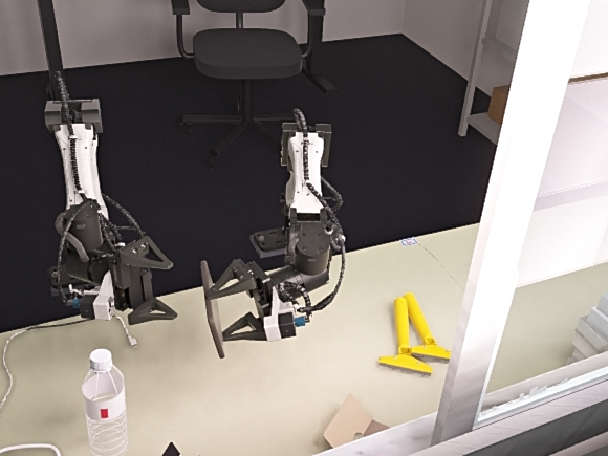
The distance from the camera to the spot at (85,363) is 1.48 m.
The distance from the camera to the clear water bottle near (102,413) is 1.21 m.
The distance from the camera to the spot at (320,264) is 1.21 m.
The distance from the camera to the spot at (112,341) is 1.53 m.
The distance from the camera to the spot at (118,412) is 1.22 m.
